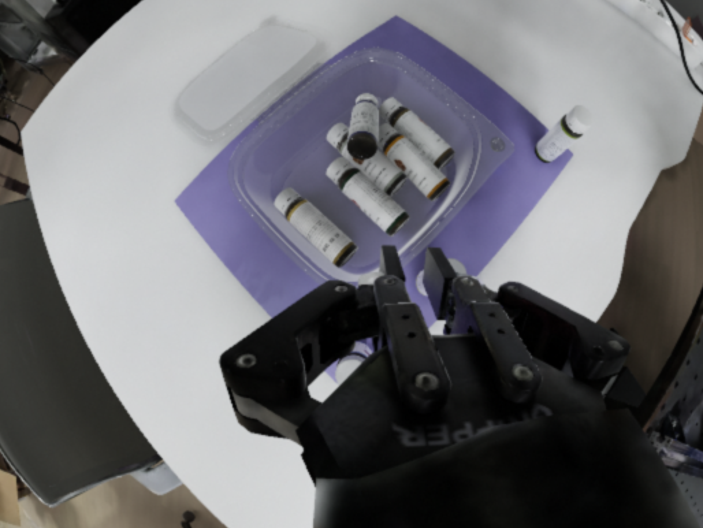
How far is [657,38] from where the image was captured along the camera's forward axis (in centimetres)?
29.1

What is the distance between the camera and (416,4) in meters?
0.31

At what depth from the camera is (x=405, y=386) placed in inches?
2.76

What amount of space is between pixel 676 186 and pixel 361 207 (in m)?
1.71

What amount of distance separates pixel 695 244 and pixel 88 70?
2.16 m

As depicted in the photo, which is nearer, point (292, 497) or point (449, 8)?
point (292, 497)

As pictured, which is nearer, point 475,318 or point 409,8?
point 475,318

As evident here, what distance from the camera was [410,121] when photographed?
262 mm

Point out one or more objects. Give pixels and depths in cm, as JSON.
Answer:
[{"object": "small bottle", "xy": [406, 123], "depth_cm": 26.3}]

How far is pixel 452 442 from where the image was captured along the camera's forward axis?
61mm

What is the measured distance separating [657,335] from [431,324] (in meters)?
1.38

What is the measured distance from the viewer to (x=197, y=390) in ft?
0.90

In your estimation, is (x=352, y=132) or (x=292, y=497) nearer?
(x=352, y=132)

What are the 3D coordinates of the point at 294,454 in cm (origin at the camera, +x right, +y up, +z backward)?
(-5.3, -17.5, -26.3)

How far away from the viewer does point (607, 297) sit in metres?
0.26

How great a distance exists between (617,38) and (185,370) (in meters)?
0.72

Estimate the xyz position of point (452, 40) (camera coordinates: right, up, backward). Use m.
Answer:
(0.114, 0.257, -0.303)

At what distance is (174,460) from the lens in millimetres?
268
